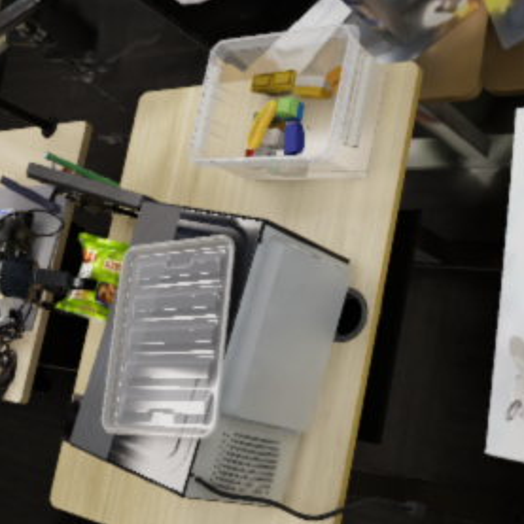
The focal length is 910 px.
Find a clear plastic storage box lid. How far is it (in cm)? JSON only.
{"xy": [182, 360], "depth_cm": 138.5}
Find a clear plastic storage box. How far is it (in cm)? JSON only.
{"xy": [220, 108], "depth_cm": 168.5}
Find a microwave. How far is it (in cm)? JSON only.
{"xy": [248, 451], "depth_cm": 141.5}
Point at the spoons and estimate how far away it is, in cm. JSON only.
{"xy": [515, 347], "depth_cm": 107.3}
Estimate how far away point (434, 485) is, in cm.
218.5
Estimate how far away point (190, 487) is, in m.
1.331
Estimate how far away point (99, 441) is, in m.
1.463
